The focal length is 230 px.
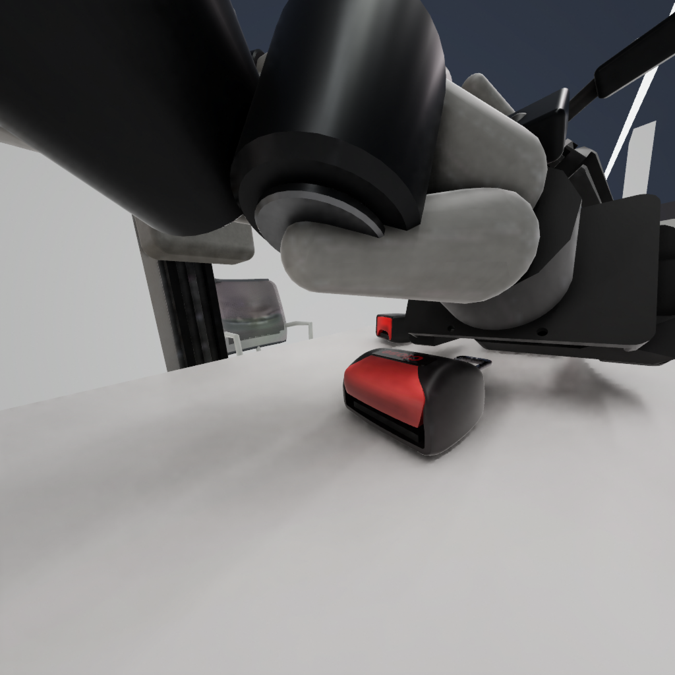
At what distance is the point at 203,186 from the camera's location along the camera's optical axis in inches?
2.55

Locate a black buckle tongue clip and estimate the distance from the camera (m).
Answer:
(402,408), 0.081 m

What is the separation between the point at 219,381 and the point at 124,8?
0.607 feet

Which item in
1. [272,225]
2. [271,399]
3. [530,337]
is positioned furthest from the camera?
[271,399]

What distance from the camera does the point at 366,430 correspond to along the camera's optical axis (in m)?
0.10

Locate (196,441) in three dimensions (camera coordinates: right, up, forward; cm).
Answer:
(-6.5, -4.8, 10.3)

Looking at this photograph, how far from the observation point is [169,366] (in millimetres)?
505

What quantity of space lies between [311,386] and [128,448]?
0.10m

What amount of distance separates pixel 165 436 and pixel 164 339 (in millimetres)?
484

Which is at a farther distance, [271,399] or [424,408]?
[271,399]

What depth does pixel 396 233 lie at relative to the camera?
0.06 m

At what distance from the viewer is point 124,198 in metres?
0.07

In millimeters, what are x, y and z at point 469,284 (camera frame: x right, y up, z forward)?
(42, 17, 72)

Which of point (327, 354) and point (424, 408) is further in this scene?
point (327, 354)

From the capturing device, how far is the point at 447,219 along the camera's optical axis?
0.207ft

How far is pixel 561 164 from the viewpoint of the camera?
0.22m

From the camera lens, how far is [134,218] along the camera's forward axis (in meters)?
0.46

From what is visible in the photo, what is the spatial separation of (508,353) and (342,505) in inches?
7.63
